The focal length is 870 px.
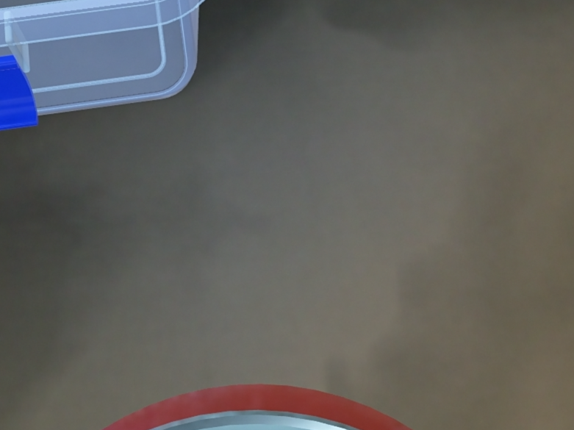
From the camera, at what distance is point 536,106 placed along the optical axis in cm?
38.4

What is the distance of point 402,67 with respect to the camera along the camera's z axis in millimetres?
390

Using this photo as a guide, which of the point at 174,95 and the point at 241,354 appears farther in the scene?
the point at 174,95

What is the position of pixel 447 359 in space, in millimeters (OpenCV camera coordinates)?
(65, 58, 349)

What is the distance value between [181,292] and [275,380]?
0.174 feet

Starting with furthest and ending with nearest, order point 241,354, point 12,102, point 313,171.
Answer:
point 313,171, point 241,354, point 12,102

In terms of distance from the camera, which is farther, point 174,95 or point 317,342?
point 174,95

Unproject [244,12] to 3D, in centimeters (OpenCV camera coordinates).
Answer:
(-1.9, -9.2, 39.7)

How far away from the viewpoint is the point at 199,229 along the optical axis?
0.36 m

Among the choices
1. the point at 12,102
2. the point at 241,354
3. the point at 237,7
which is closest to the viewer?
the point at 12,102

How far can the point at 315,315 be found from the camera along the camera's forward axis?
35.4cm

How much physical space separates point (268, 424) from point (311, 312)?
277 mm

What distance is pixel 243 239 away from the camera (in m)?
0.36

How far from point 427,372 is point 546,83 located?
14.1 cm

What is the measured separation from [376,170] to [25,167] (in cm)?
15.1

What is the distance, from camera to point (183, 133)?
378 mm

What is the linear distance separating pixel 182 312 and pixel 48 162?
89 mm

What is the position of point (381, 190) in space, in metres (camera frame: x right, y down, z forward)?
(0.040, -0.010, 0.371)

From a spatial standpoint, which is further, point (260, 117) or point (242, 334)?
point (260, 117)

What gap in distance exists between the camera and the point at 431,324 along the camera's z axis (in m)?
0.35

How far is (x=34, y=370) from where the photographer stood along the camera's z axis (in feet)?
1.13

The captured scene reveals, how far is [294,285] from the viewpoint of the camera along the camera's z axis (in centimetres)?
35.8

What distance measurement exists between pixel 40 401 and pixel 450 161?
19.7 centimetres
